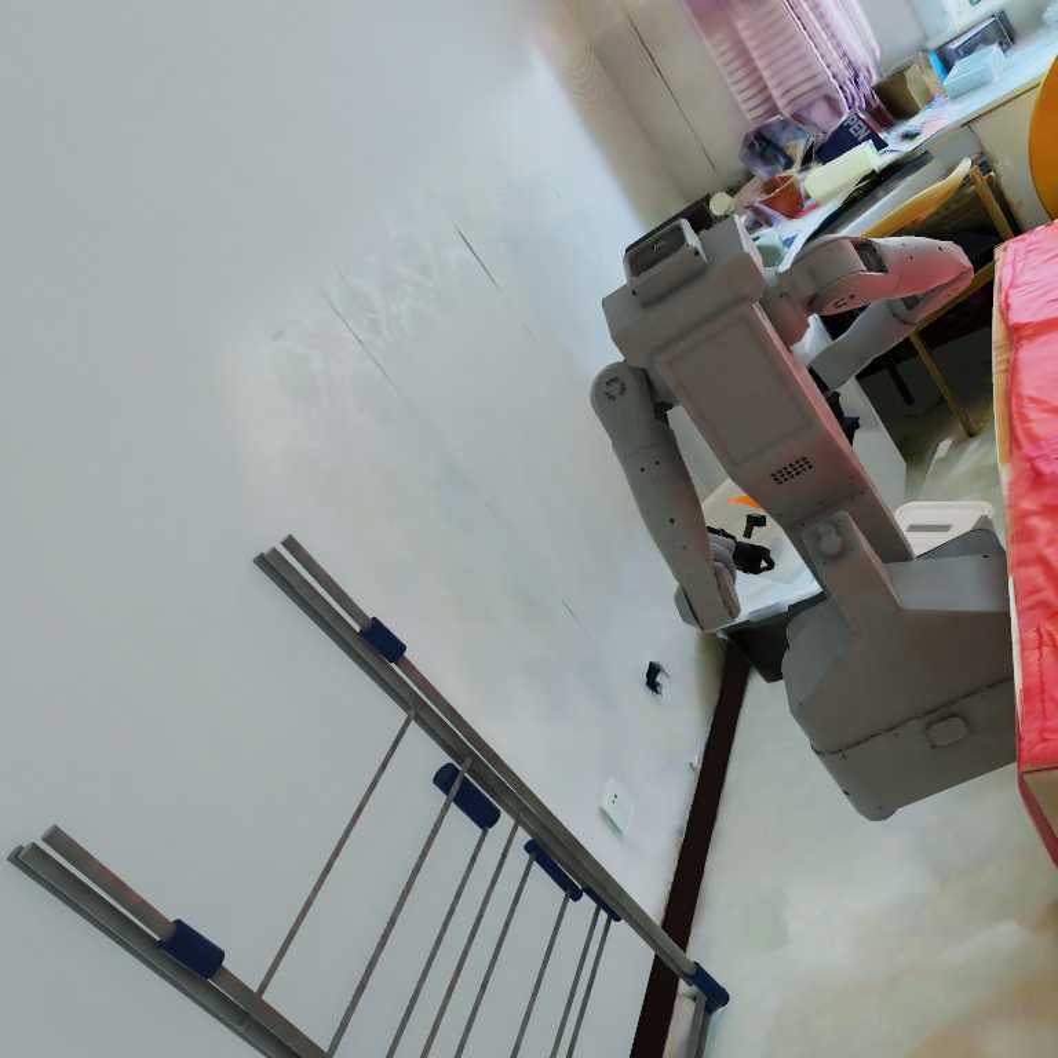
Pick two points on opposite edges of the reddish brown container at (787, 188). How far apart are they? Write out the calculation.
Real size: about 15.9 cm
Opposite edges: (748, 209), (801, 191)
Size in the image = sqrt((801 - 748)^2 + (209 - 191)^2) = 56 px
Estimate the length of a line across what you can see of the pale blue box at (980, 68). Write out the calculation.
Real size: about 19.4 cm
Opposite edges: (944, 88), (1004, 57)
Size in the image = sqrt((1004 - 944)^2 + (88 - 57)^2) = 68 px
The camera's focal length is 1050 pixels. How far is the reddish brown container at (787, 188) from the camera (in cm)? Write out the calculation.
Distance from the camera = focal length * real size / size in the image = 1050 * 15.9 / 56 = 298.1 cm
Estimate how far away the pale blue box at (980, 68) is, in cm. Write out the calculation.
Distance from the camera = focal length * real size / size in the image = 1050 * 19.4 / 68 = 299.6 cm
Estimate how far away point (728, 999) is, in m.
2.042
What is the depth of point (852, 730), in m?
2.011
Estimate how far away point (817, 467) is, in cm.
189.1
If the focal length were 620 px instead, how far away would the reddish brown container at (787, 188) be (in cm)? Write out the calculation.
Distance from the camera = focal length * real size / size in the image = 620 * 15.9 / 56 = 176.0 cm
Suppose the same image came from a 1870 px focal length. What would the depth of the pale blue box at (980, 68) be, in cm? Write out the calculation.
Distance from the camera = focal length * real size / size in the image = 1870 * 19.4 / 68 = 533.5 cm
